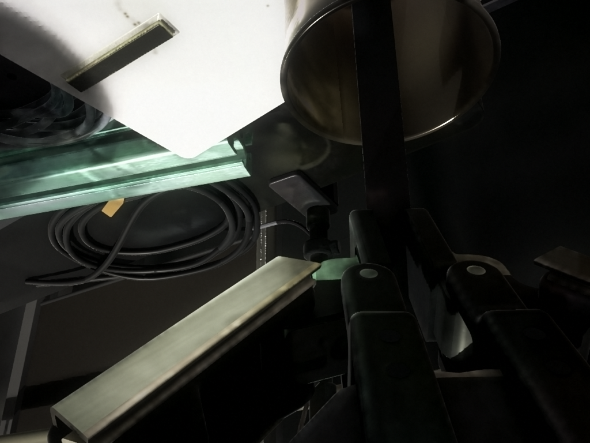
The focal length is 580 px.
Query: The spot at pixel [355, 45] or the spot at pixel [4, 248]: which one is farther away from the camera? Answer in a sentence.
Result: Of the spot at pixel [355, 45] and the spot at pixel [4, 248], the more remote from the camera is the spot at pixel [4, 248].
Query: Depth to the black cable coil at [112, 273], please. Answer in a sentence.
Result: Along the camera's viewing axis, the black cable coil at [112, 273] is 0.585 m out.
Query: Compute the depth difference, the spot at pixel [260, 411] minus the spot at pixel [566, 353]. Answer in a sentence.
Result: With the spot at pixel [566, 353] set to zero depth, the spot at pixel [260, 411] sits at 0.028 m.
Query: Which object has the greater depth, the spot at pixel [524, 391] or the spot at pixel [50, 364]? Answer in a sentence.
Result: Depth comparison of the spot at pixel [524, 391] and the spot at pixel [50, 364]: the farther is the spot at pixel [50, 364].
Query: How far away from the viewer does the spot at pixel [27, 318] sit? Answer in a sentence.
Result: Measured from the camera, the spot at pixel [27, 318] is 1.920 m away.
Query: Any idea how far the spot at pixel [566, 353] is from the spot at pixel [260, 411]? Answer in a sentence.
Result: The distance from the spot at pixel [566, 353] to the spot at pixel [260, 411] is 0.060 m.
